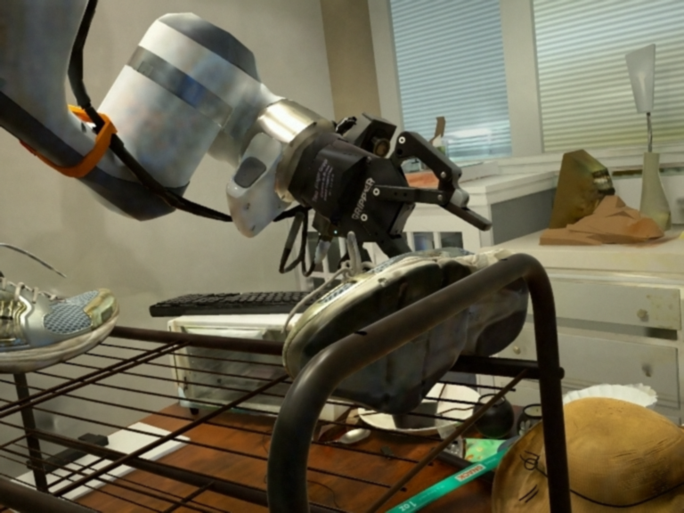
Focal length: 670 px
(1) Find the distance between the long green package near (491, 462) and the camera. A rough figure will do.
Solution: 94cm
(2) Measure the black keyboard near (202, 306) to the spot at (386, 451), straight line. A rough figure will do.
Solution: 48cm
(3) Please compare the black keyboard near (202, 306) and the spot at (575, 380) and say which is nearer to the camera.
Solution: the black keyboard near (202, 306)
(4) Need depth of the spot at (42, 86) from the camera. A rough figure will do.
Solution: 41cm
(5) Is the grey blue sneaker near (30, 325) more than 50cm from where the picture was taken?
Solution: yes
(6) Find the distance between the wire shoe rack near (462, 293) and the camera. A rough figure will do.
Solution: 37cm
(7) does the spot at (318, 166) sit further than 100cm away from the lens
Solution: no
